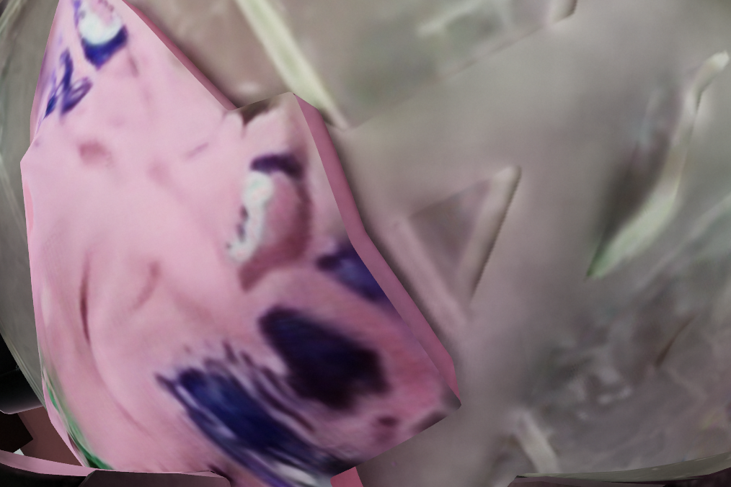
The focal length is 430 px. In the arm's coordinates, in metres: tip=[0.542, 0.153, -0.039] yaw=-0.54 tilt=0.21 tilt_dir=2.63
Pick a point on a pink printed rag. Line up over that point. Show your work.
Pink printed rag: at (179, 191)
Where the gripper would land: (392, 395)
Error right in the picture ~ -0.046 m
Error up in the picture ~ 0.061 m
Picture right, in the arm's axes = (cos(yaw), sin(yaw)) = (cos(-0.54), sin(-0.54)) = (0.858, -0.514)
Picture up, in the arm's axes = (-sin(yaw), cos(yaw)) = (0.514, 0.858)
Move = error right * picture right + error up * picture up = -0.046 * (0.858, -0.514) + 0.061 * (0.514, 0.858) = (-0.008, 0.076) m
Target = tip + move = (0.542, 0.153) + (-0.008, 0.076) = (0.534, 0.229) m
Length of the move = sqrt((-0.008)**2 + 0.076**2) = 0.076 m
Already lined up (within 0.02 m)? 0.076 >= 0.02, so no
